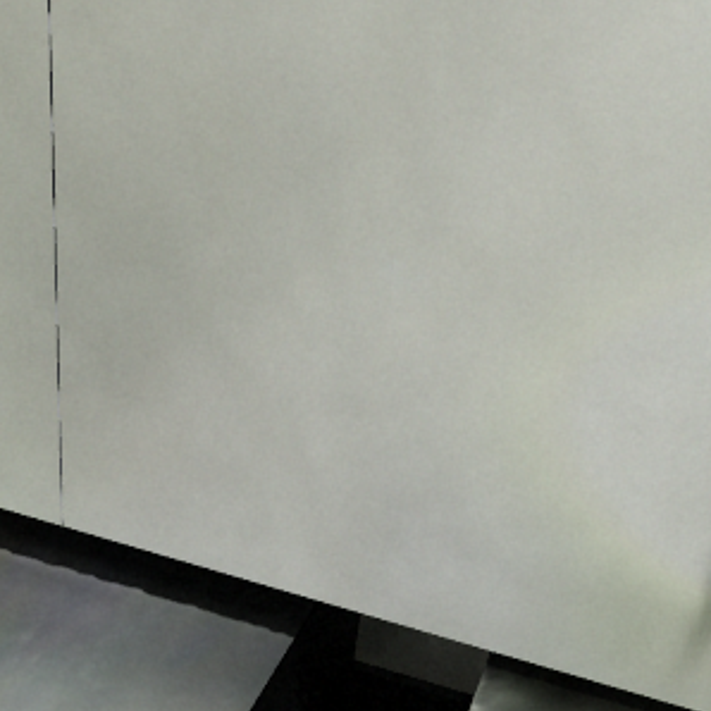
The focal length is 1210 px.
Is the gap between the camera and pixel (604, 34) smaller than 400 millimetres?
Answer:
No.
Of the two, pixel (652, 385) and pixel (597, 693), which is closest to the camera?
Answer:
Pixel (652, 385).
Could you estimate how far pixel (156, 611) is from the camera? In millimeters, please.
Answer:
835 millimetres.
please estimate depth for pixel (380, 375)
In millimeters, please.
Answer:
705 millimetres.
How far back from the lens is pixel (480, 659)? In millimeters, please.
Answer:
1210 millimetres.
